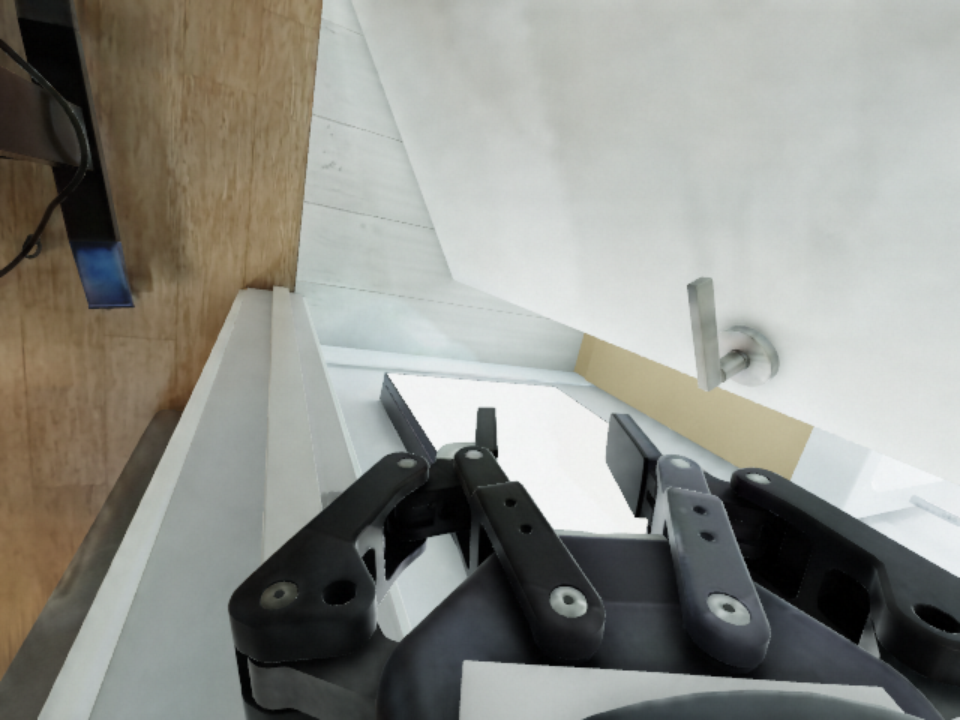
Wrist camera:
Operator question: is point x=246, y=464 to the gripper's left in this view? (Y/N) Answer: Y.
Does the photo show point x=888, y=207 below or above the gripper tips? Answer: Above.
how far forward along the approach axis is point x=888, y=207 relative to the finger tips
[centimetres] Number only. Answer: 15.4
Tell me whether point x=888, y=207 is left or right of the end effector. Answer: right
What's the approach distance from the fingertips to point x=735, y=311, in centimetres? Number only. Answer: 28.3
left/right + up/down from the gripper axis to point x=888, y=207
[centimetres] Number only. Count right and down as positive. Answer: [24.8, -9.6]
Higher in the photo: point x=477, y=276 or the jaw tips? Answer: Point x=477, y=276.
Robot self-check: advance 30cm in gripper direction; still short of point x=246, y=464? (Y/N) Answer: N.
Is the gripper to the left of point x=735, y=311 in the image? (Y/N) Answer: Y.
